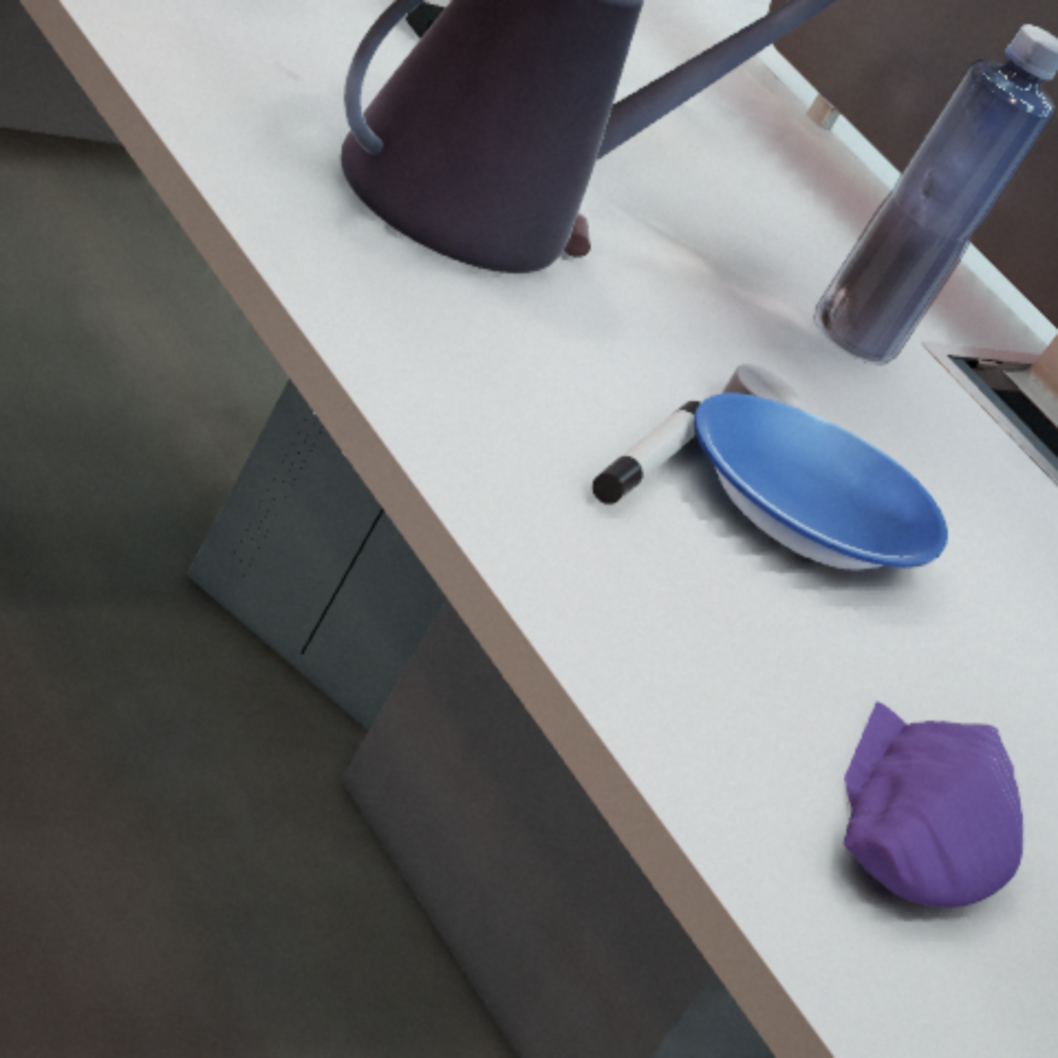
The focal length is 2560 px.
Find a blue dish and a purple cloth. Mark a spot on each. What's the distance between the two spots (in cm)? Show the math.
Blue dish: pixel (860, 525), depth ≈ 144.3 cm
Purple cloth: pixel (953, 843), depth ≈ 115.9 cm
Gap across the image ≈ 14.4 cm
Depth gap = 144.3 - 115.9 = 28.4 cm
Straight-line distance = √(gap across the image² + depth gap²) = √(14.4² + 28.4²) = 31.8 cm
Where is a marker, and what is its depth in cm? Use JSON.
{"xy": [653, 441], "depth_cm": 137.2}
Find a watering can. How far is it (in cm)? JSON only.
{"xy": [547, 82], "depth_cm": 143.9}
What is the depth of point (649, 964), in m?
2.022
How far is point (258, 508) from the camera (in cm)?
240.5
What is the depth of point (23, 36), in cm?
286.1
